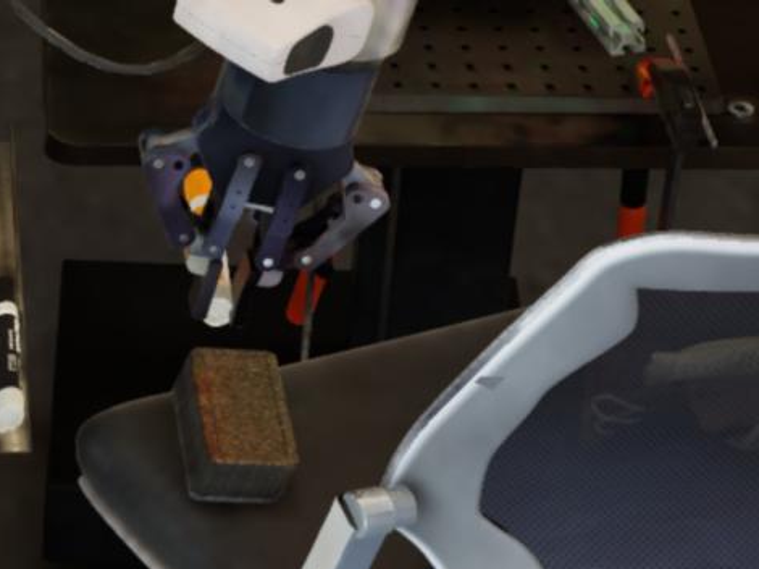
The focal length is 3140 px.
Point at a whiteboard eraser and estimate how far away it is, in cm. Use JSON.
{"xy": [236, 395], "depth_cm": 184.9}
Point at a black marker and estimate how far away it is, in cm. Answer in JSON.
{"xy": [8, 396], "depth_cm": 163.4}
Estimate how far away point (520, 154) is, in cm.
206.9
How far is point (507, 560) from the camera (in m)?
1.489
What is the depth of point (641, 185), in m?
2.116
